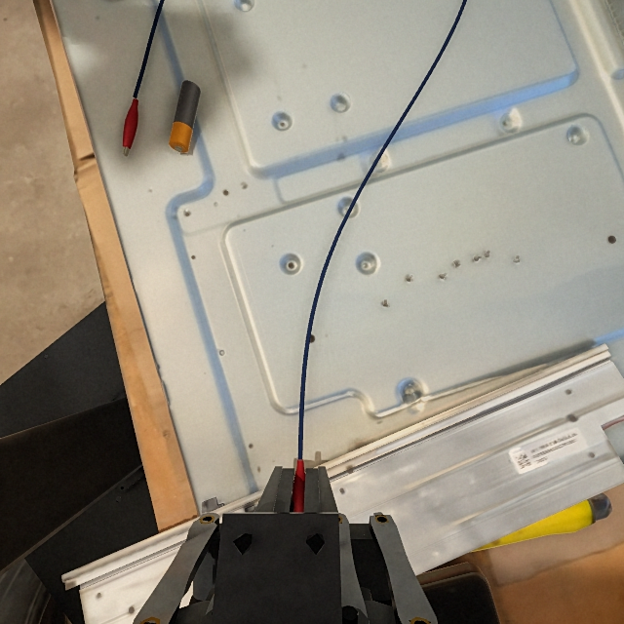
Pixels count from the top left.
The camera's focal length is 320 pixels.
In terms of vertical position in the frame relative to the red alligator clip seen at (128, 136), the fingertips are further down.
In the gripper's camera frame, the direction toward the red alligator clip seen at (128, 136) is up.
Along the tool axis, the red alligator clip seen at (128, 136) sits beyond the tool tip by 3 cm.
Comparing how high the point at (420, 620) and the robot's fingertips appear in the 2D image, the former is lower.
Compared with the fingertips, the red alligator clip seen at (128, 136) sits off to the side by 13 cm to the left.
